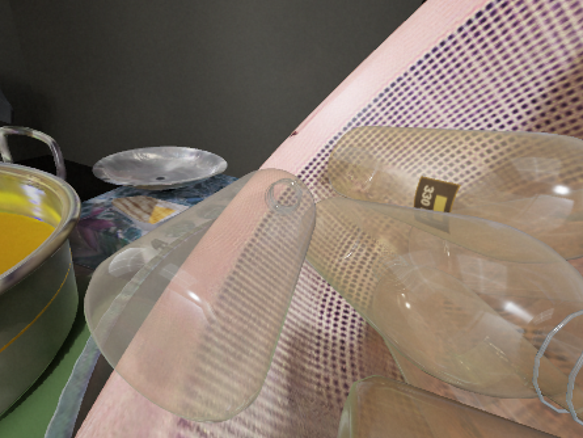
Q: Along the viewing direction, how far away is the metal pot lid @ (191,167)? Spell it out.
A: fifty-five centimetres
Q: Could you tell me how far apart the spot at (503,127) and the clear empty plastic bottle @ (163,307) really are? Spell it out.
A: twenty-eight centimetres
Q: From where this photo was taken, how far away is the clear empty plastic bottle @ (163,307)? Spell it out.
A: five centimetres
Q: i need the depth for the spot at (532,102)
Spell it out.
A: twenty-two centimetres
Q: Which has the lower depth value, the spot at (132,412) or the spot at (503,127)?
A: the spot at (132,412)
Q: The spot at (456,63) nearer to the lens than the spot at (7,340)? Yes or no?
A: no
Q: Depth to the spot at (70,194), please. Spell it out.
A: nineteen centimetres
